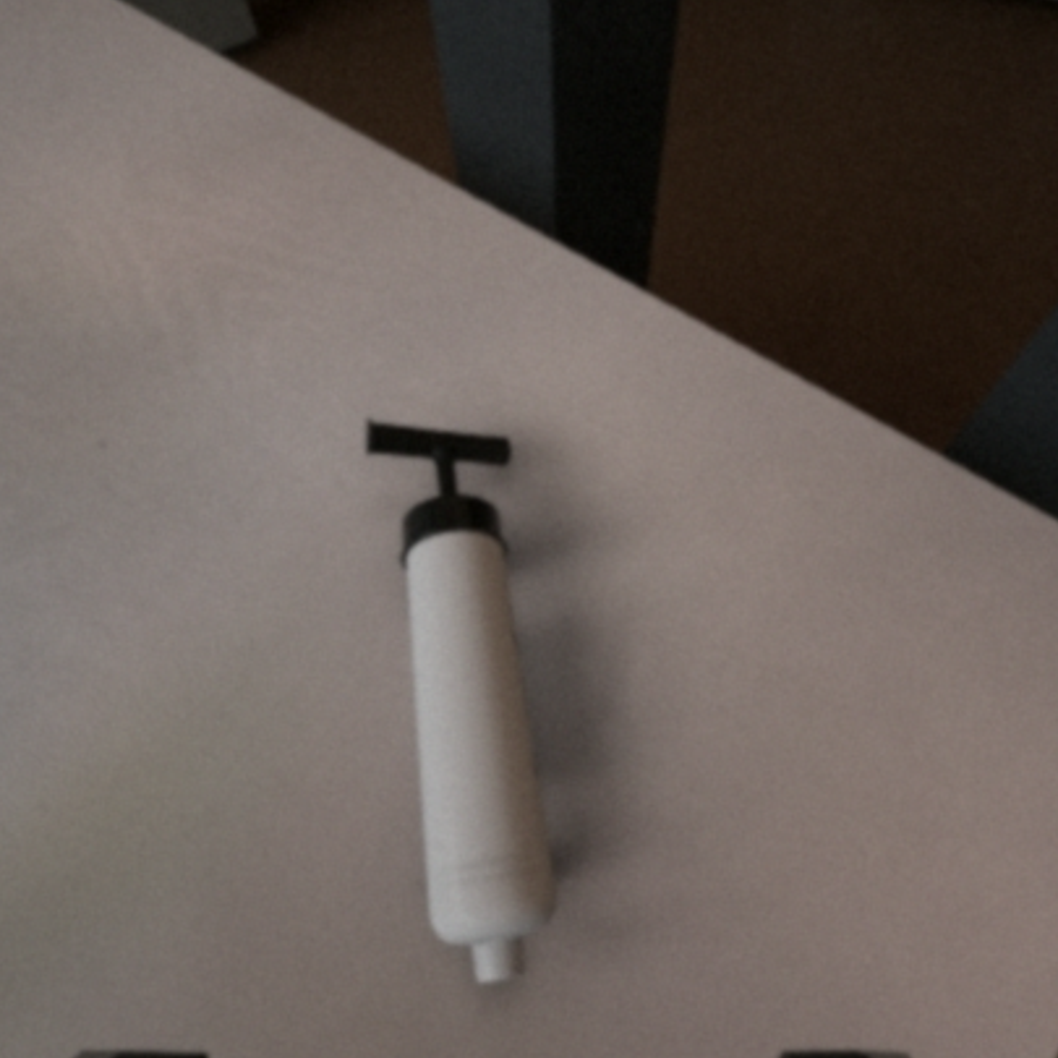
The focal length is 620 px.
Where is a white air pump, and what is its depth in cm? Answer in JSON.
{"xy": [505, 837], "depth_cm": 16.4}
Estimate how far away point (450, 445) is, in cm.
24.6
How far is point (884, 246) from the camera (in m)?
1.516
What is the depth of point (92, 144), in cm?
44.5
